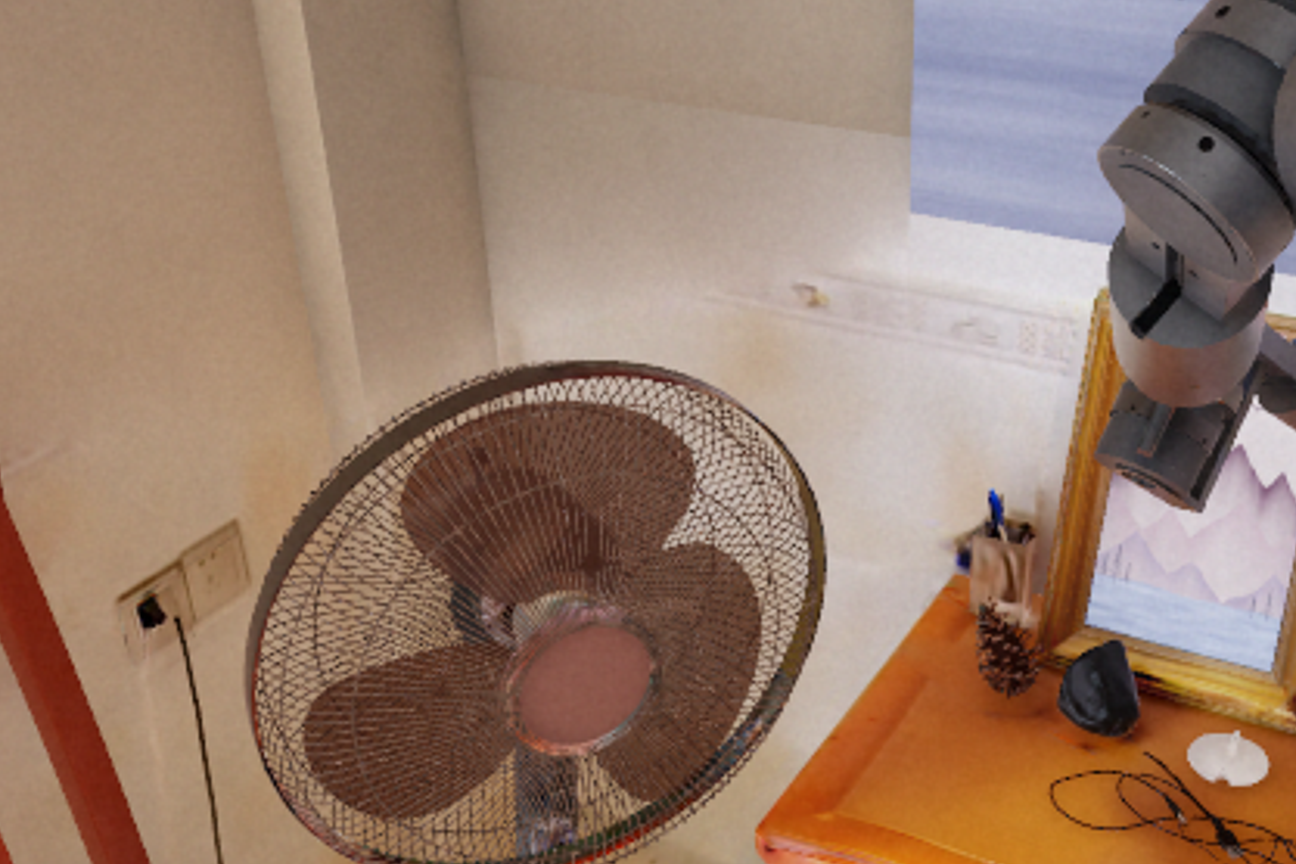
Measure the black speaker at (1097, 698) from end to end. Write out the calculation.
Physical span ~ 8.4 cm
Edge pixels: (1085, 649), (1106, 735)
Span in the image = sqrt((1106 - 1085)**2 + (735 - 649)**2) = 89 px
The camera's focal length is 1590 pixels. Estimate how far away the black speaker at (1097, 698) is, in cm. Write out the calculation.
Distance from the camera = focal length * physical span / span in the image = 1590 * 8.4 / 89 = 150.1 cm
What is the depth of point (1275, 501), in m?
1.549
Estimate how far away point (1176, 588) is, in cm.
160.5
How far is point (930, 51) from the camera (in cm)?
157.7
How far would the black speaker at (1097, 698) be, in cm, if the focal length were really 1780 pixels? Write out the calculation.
Distance from the camera = focal length * physical span / span in the image = 1780 * 8.4 / 89 = 168.0 cm
